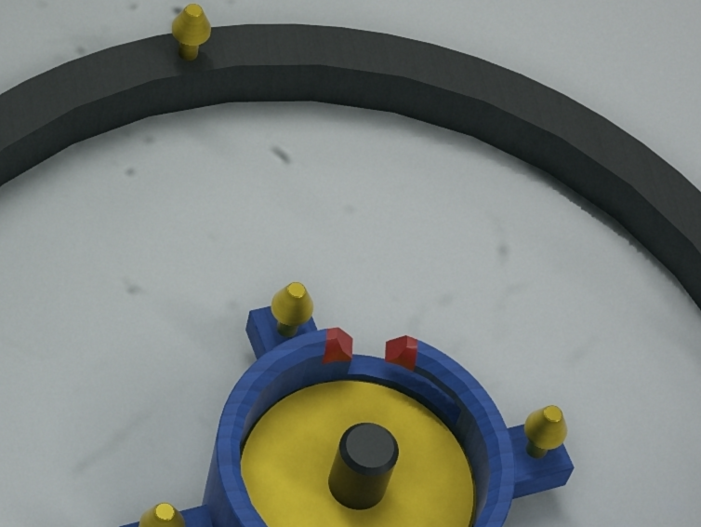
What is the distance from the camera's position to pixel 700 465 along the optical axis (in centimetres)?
45.9

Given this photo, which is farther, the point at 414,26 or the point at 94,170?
the point at 414,26

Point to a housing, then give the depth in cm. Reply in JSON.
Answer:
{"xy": [422, 370], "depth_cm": 42.5}

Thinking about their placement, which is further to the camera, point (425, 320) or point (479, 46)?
point (479, 46)

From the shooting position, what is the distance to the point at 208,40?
48.5cm

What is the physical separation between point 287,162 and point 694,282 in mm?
100

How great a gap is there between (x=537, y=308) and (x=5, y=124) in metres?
0.129

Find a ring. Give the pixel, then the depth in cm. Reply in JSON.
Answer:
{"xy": [112, 91], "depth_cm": 47.2}

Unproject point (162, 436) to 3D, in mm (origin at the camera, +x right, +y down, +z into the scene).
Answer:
(-40, 37, 442)

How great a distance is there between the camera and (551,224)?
0.490 metres

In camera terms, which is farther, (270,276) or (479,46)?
(479,46)

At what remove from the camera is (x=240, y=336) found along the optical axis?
1.504 feet

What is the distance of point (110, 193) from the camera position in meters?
0.475

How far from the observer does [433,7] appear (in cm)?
52.2

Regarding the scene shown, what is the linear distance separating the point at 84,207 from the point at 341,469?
0.335ft

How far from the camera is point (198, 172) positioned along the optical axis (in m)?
0.482

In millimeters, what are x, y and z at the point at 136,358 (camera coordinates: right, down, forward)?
(-47, 21, 451)

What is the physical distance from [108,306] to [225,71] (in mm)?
65

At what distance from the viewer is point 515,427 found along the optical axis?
439 mm
